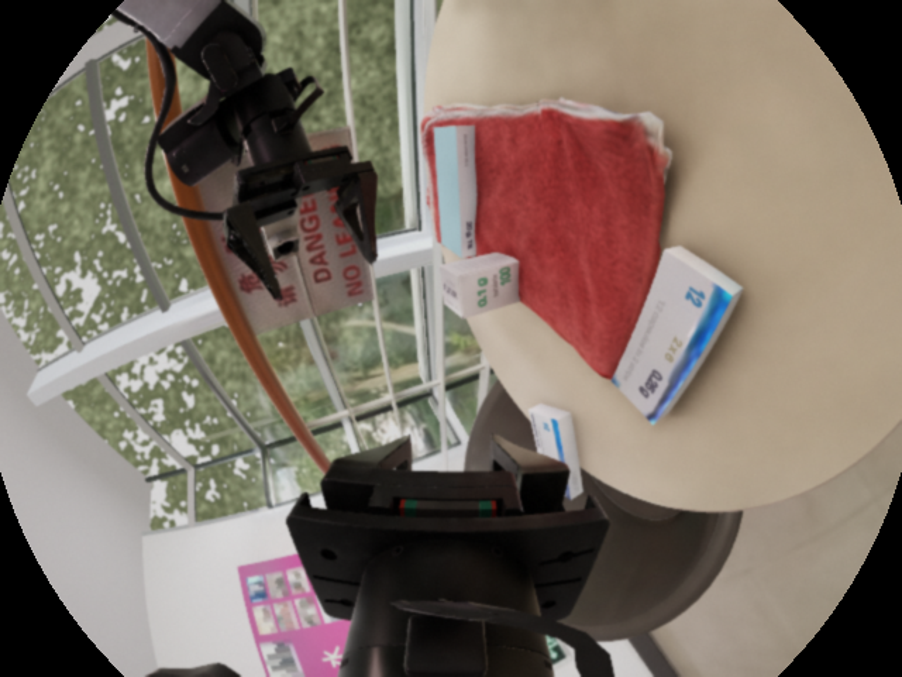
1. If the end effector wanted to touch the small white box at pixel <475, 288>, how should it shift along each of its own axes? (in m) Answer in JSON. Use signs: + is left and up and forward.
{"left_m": -0.022, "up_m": 0.084, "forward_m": 0.123}
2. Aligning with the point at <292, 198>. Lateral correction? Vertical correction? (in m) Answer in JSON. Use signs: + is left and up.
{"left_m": 0.137, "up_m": 0.169}
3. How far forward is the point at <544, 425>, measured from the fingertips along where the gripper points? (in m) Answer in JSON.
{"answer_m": 0.147}
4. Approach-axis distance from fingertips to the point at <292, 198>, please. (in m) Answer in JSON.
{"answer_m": 0.093}
